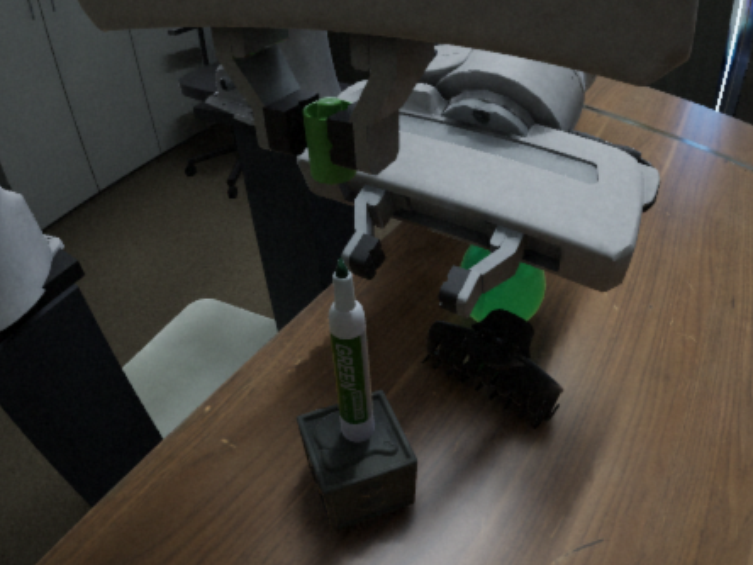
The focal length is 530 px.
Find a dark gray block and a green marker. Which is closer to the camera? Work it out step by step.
Dark gray block: at (331, 457), depth ≈ 28.1 cm
Green marker: at (353, 362), depth ≈ 23.9 cm
Compare the depths: 23.9 < 28.1
Closer to the camera: green marker
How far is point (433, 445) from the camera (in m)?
0.343
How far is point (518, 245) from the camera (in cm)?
24.7
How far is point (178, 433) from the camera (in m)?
0.360
